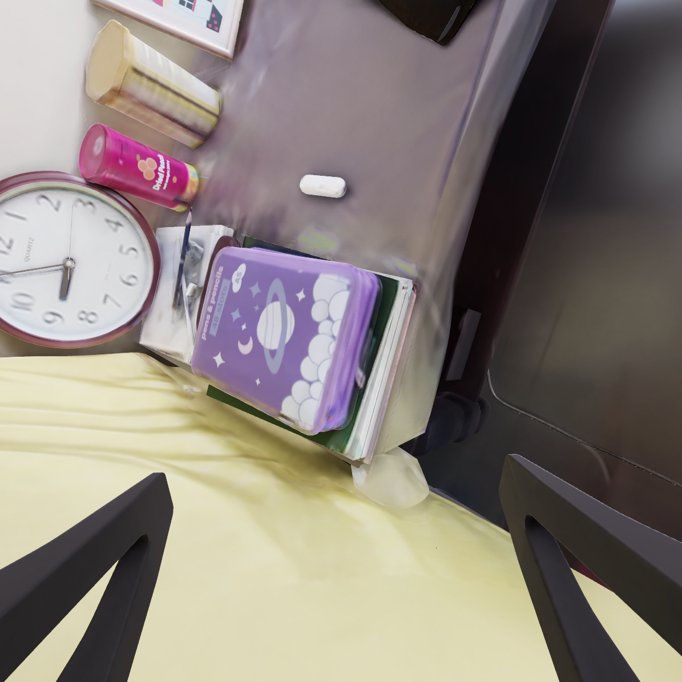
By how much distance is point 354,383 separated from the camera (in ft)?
1.472

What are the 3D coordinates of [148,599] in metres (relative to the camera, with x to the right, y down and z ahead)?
(-0.045, 0.061, 0.097)

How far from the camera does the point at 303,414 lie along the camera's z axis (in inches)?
17.24

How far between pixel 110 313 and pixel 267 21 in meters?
0.518

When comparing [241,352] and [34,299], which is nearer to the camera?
[241,352]

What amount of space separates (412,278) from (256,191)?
0.982ft

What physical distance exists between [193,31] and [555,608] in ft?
2.669

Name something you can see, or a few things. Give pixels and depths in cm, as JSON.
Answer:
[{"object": "round wall clock", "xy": [54, 283], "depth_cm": 63.0}, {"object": "cylinder tin", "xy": [166, 95], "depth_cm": 61.0}, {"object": "book", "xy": [368, 456], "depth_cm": 48.1}, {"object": "pink cylindrical tin", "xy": [164, 185], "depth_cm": 65.5}, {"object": "purple pencil case", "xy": [292, 381], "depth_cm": 44.5}]

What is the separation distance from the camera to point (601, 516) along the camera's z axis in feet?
0.247

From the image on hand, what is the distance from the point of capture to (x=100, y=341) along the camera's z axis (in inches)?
26.42

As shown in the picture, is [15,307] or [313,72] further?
[15,307]

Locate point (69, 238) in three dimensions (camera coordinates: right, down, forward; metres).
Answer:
(-0.412, -0.156, 0.626)

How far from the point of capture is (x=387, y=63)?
0.501 meters

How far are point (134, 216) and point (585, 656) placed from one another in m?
0.728

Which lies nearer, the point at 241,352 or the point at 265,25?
the point at 241,352

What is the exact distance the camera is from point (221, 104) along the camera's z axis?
67.8 centimetres

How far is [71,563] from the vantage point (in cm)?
7.1

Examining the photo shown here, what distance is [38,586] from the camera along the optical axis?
0.208 feet
